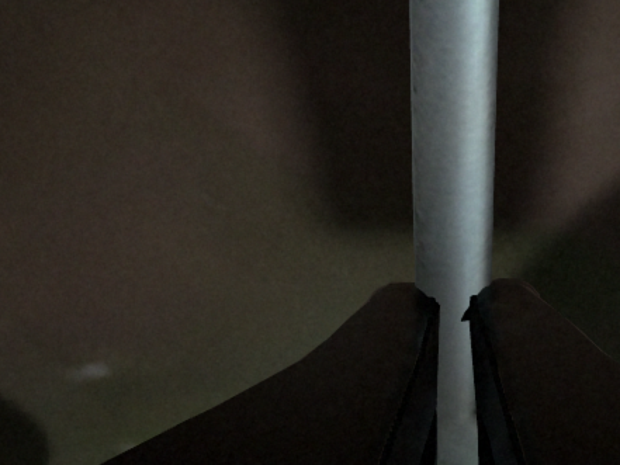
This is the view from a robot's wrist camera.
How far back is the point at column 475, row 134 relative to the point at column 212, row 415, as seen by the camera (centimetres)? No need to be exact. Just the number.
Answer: 3
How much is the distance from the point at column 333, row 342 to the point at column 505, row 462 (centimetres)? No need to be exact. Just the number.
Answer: 2
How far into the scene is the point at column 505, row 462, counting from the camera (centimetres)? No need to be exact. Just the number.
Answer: 9
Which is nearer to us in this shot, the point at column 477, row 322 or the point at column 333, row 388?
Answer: point at column 333, row 388
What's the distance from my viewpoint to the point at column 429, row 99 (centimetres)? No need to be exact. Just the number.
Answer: 11
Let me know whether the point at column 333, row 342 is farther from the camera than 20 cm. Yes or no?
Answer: no
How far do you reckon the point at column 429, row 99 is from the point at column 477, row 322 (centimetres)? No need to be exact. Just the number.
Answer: 2
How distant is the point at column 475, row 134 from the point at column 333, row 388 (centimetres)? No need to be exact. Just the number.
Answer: 3
